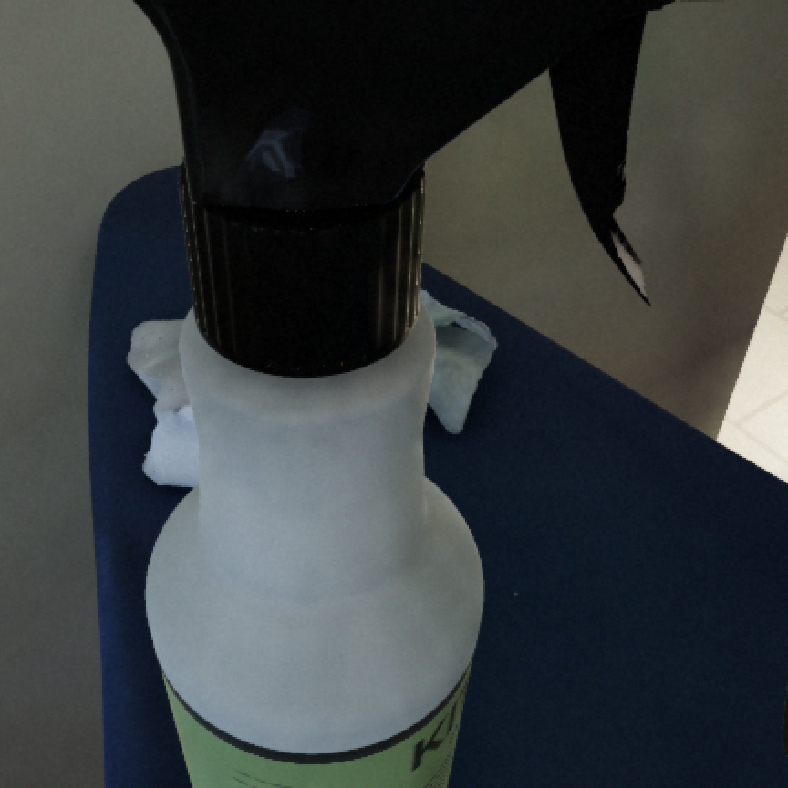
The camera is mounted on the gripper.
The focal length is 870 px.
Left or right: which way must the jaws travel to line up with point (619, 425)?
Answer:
Right.
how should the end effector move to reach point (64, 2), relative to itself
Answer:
Left: 14.5 cm, up: 13.0 cm, forward: 40.3 cm.
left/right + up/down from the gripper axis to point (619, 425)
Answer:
Right: 11.8 cm, down: 6.0 cm.
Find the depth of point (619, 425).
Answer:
Around 37.4 cm.
